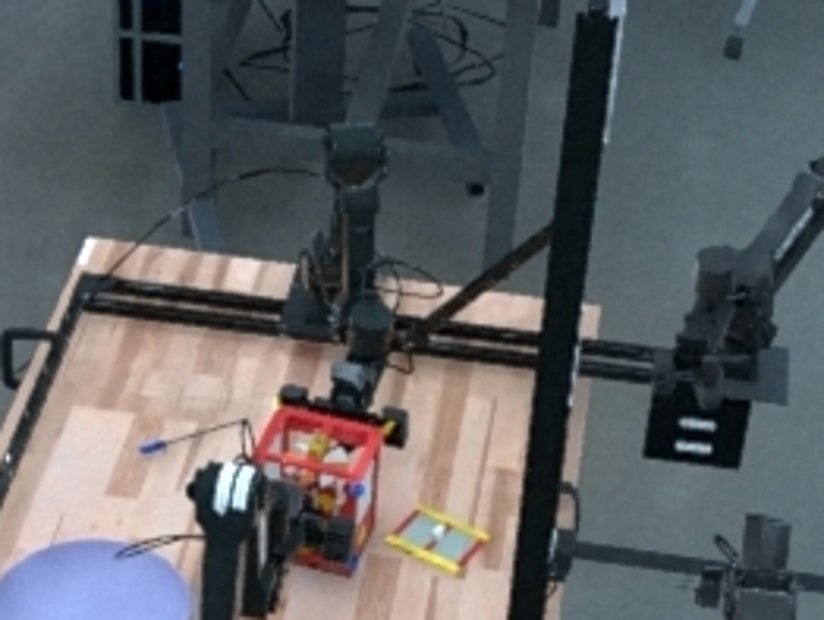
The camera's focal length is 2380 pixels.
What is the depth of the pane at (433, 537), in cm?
337.9
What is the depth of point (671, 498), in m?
4.504
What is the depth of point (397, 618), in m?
3.098
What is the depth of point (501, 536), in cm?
324.3
